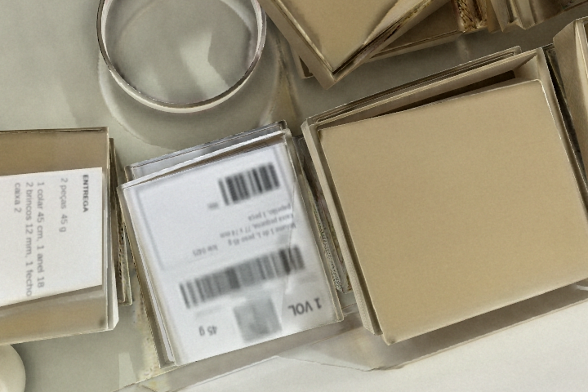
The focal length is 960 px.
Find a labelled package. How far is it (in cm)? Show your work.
Position in the image: (210, 256)
Edge pixels: (199, 156), (252, 345)
Size in pixels = sqrt((252 - 199)**2 + (345 - 156)**2) = 196 px
Real size ~ 8.1 cm
Distance from the camera = focal length * real size / size in pixels = 960 * 8.1 / 196 = 39.7 cm
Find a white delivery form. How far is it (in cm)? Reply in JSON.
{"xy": [37, 249], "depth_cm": 38.2}
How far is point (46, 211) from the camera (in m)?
0.39
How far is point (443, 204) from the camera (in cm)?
30.9
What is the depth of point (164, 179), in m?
0.39
